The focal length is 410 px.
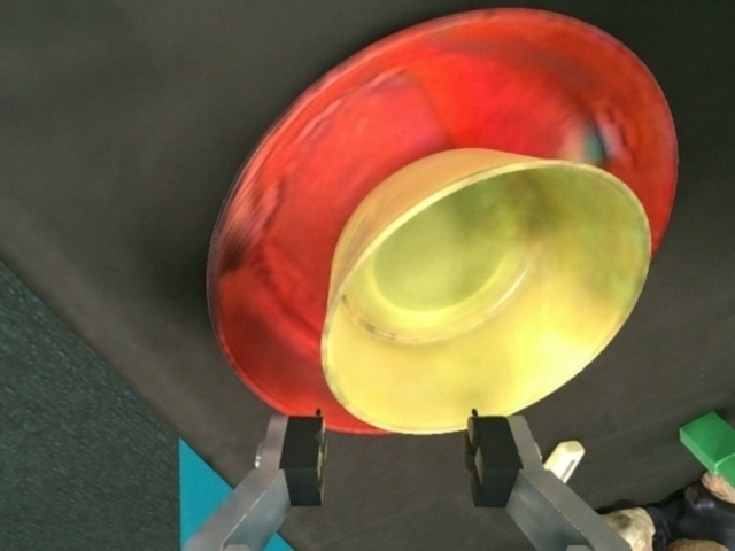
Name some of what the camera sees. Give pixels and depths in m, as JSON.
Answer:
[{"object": "green toy block", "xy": [708, 449], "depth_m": 0.345}, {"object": "yellow bowl", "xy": [449, 272], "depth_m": 0.183}]

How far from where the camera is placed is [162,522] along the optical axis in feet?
4.14

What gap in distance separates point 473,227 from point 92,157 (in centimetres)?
13.9

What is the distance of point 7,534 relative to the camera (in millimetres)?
1109

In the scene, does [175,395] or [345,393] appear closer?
[345,393]

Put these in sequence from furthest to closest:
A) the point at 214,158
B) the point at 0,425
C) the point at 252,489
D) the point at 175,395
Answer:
the point at 0,425
the point at 175,395
the point at 214,158
the point at 252,489

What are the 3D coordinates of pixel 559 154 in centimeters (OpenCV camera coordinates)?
(7.7, -4.9, 16.4)

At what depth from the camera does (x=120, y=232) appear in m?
0.14

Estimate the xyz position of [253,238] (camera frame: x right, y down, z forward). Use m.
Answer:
(-0.042, -0.014, 0.149)

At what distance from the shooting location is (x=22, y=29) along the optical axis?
0.346 feet

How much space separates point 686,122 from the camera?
17.4 cm

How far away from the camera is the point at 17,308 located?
2.434 ft

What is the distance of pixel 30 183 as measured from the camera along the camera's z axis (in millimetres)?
126

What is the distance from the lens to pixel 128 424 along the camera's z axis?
3.213ft

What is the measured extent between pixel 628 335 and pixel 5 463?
50.98 inches

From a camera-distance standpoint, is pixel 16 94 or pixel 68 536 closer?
pixel 16 94

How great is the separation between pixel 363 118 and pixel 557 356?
0.422 ft

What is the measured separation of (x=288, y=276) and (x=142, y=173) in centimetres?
6.3
